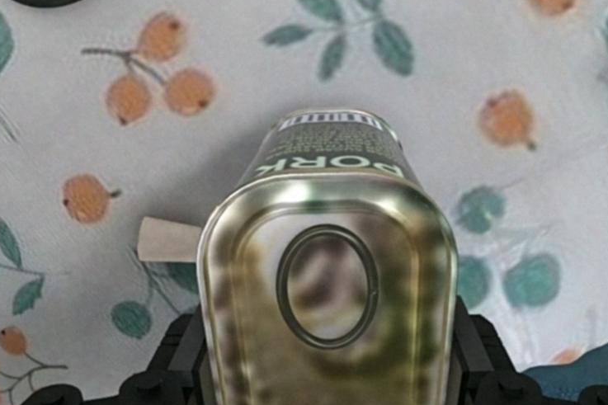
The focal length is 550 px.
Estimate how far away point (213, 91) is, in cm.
22.2
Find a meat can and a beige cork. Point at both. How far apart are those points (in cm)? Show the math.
Meat can: at (300, 228), depth ≈ 10.4 cm
Beige cork: at (164, 243), depth ≈ 23.2 cm
Difference across the image ≈ 6.9 cm
Depth difference = 23.2 - 10.4 = 12.8 cm
Total distance = sqrt(difference across the image^2 + depth difference^2) = sqrt(6.9^2 + 12.8^2) = 14.5 cm
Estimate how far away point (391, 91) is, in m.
0.22
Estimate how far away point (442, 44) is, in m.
0.21
